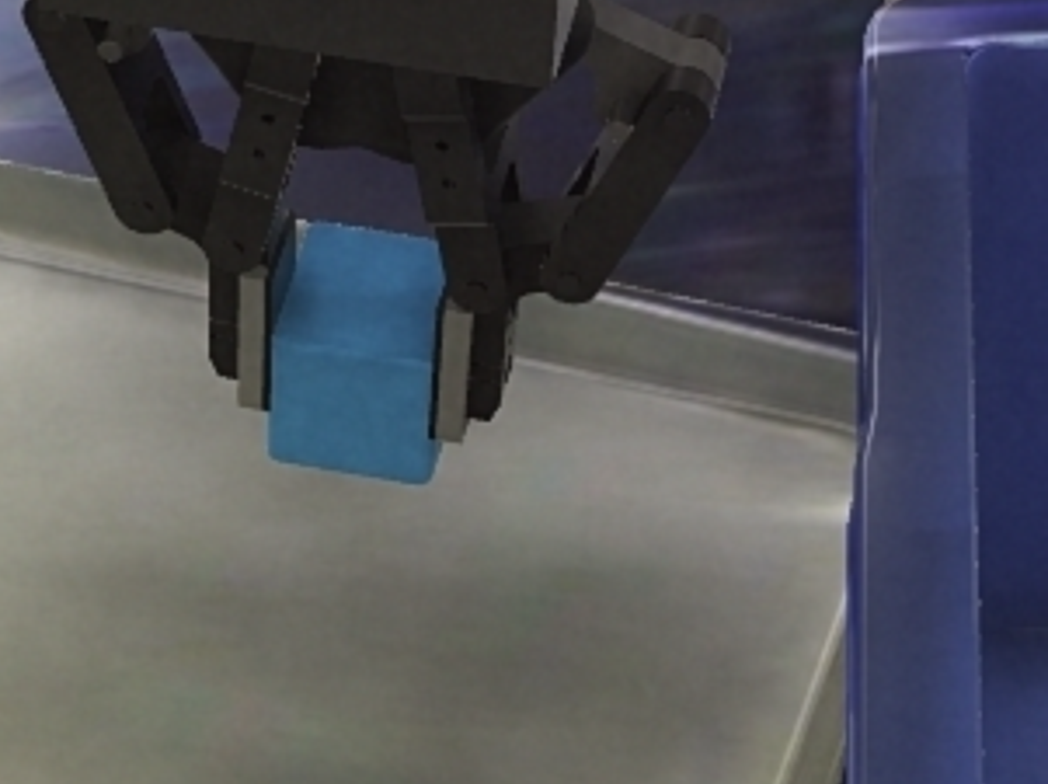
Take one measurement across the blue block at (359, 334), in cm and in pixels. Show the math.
Physical size ≈ 4.9 cm
Endpoints: (353, 473), (364, 230)
Size in the image = sqrt((364 - 353)^2 + (473 - 230)^2) = 243 px
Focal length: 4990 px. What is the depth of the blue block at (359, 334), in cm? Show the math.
Distance = focal length * physical size / size in the image = 4990 * 4.9 / 243 = 100.6 cm
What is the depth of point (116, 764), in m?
1.04
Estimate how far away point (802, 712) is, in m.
1.05
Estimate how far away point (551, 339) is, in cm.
112.5
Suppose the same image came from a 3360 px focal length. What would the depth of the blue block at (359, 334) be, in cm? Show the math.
Distance = focal length * physical size / size in the image = 3360 * 4.9 / 243 = 67.8 cm
